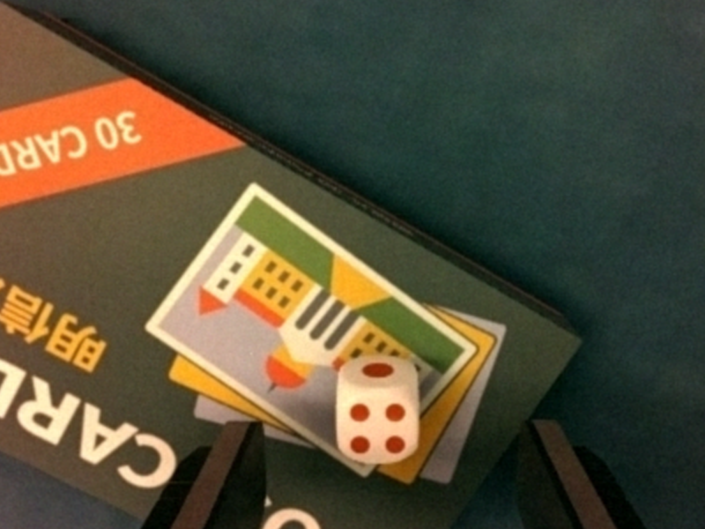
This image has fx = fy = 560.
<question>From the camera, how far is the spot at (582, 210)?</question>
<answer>5.3 in</answer>
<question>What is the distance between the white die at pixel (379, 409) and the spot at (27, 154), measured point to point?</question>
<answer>3.6 in</answer>
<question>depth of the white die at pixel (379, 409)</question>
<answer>4.5 in</answer>
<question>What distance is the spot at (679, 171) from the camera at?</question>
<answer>5.1 in</answer>
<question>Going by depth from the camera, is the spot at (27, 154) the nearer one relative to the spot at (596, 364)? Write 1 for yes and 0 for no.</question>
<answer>1</answer>
